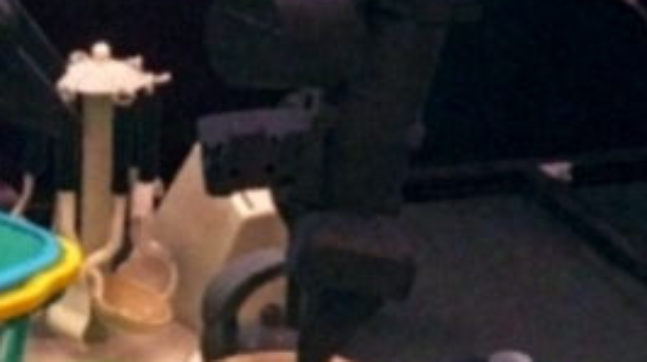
Operator: When you look at this picture and think about how far things are from the camera, which would you say is nearer, the spot at pixel (560, 351) or the spot at pixel (319, 210)?
a) the spot at pixel (319, 210)
b) the spot at pixel (560, 351)
Robot: a) the spot at pixel (319, 210)
Operator: Guess how far the toy ladle at (120, 300) is from the lens.
a) 8.76 metres
b) 1.97 metres
c) 4.15 metres
Robot: b) 1.97 metres
Operator: What depth does the camera see the spot at pixel (558, 278) at?
a) 2.18 metres
b) 1.09 metres
Robot: a) 2.18 metres
